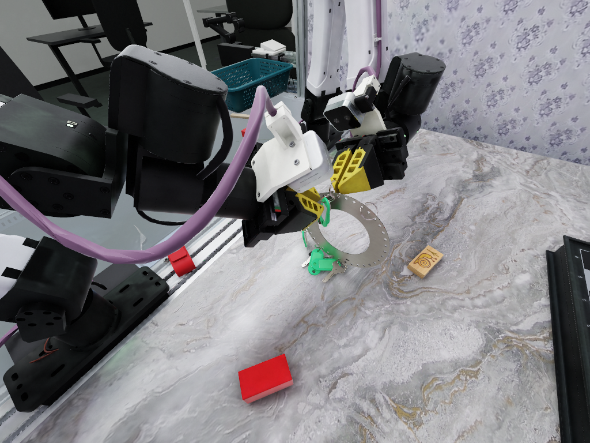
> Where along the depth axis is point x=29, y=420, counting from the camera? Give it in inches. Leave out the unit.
11.9
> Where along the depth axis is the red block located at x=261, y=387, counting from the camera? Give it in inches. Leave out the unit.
11.1
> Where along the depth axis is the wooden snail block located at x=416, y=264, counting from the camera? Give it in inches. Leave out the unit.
15.9
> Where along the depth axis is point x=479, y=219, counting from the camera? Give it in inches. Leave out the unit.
18.9
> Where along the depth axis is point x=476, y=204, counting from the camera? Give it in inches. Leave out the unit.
20.1
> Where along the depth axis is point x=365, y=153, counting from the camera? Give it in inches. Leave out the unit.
12.4
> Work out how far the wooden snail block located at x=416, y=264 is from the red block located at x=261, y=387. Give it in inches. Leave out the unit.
11.6
